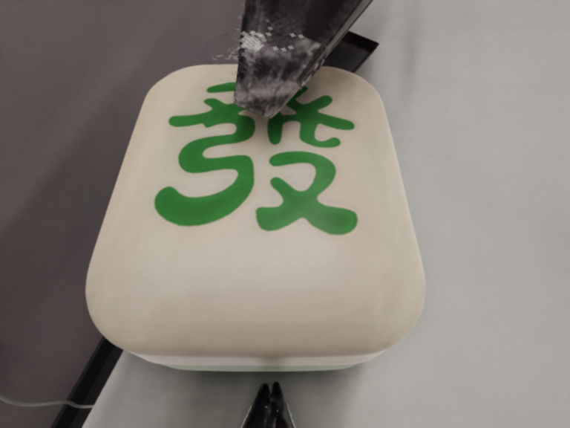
In this image, the depth of point x=274, y=336 is roughly 7.0 cm.
Of point x=568, y=177 and point x=28, y=143, the one nearer the lens is point x=568, y=177.
Seen from the camera, of point x=200, y=15 and point x=21, y=197 the further one is point x=200, y=15.
